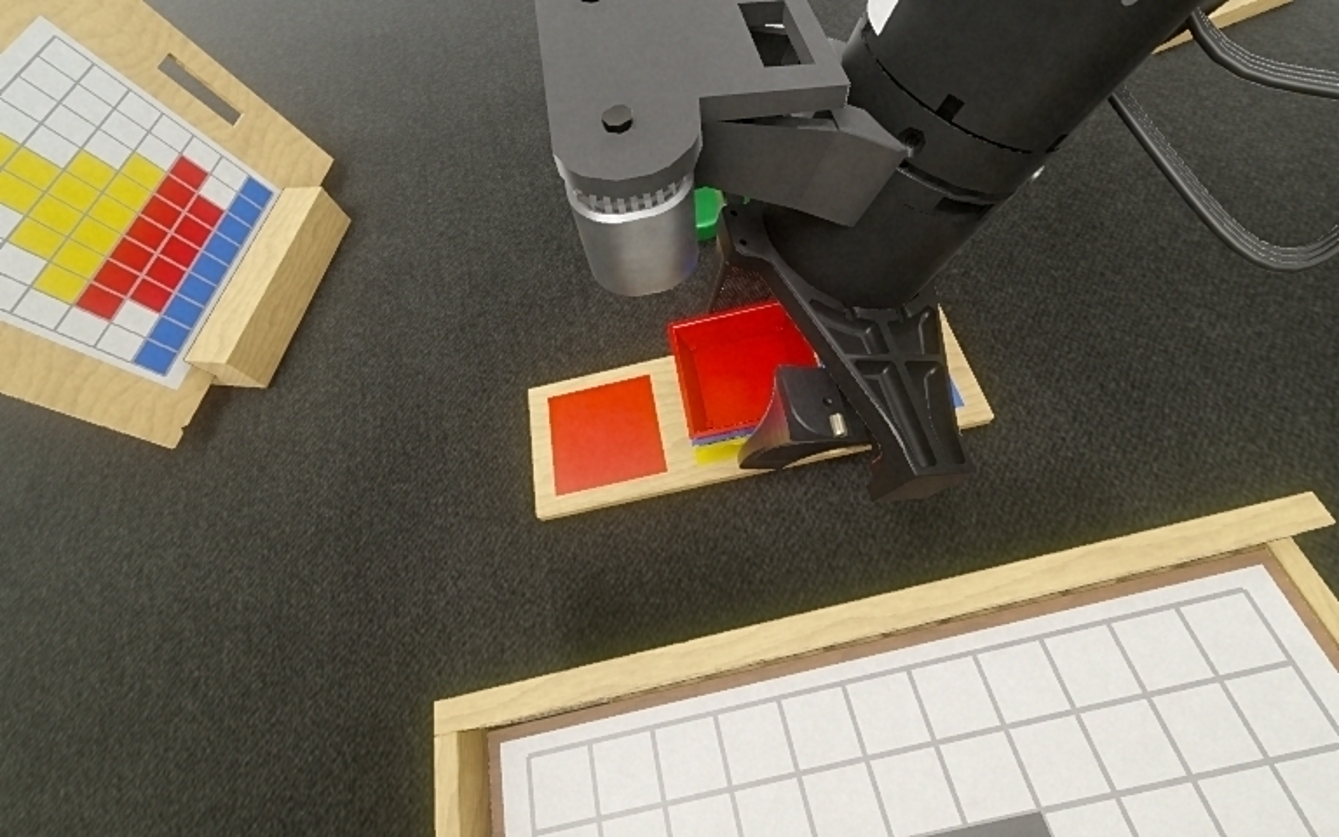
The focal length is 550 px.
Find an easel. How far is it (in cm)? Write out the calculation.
Location: (290, 262)
Edges: (217, 385), (328, 195)
Size in pixels = √((328 - 217)² + (385 - 195)²) = 220 px
True size ≈ 13.5 cm
Depth = focal length · true size / size in pixels = 550 · 13.5 / 220 = 33.8 cm
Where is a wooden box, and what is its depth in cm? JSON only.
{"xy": [469, 783], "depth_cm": 14.0}
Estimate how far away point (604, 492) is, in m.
0.255
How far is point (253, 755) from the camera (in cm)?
23.8
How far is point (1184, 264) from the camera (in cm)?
26.8
